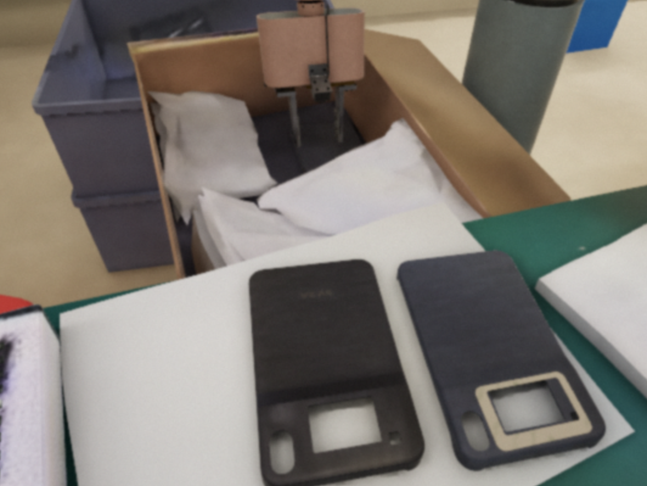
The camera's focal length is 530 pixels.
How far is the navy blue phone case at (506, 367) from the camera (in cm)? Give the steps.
True size ≈ 20.1 cm
Edges: (468, 253), (536, 457)
Size in pixels = √((536 - 468)² + (457 - 253)²) = 215 px
Depth = focal length × true size / size in pixels = 530 × 20.1 / 215 = 49.5 cm
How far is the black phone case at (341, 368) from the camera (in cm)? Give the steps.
True size ≈ 12.1 cm
Edges: (255, 385), (400, 358)
Size in pixels = √((400 - 255)² + (385 - 358)²) = 147 px
Depth = focal length × true size / size in pixels = 530 × 12.1 / 147 = 43.6 cm
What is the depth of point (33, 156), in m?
1.758
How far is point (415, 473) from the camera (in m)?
0.393
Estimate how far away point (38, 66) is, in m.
2.181
